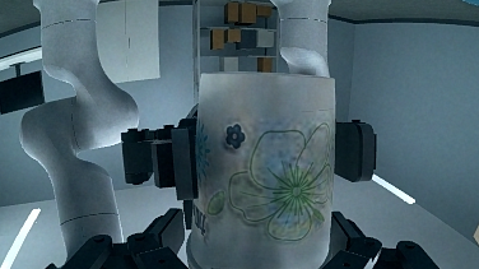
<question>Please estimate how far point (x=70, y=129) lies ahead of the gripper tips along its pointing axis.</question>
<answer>22 centimetres</answer>
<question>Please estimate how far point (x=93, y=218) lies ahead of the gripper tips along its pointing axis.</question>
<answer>16 centimetres</answer>
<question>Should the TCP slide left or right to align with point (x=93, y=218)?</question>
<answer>Left</answer>
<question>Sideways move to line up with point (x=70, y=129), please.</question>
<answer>Left: 32 centimetres</answer>
